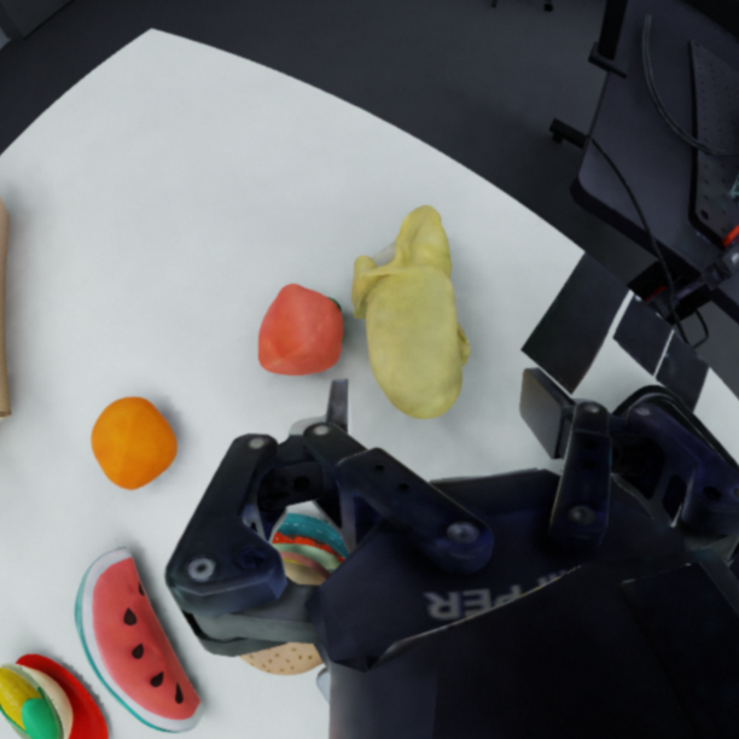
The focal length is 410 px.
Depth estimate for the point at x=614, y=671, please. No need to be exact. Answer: 1 inch.
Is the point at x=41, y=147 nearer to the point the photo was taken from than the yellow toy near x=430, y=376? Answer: No.
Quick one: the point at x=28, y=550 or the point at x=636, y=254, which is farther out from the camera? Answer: The point at x=636, y=254.
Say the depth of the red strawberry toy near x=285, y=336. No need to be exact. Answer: 9 inches.
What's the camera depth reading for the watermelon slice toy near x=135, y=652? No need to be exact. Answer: 7 inches.
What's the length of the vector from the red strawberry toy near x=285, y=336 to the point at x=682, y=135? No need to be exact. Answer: 17 inches.
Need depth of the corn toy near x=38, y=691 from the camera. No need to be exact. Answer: 7 inches.
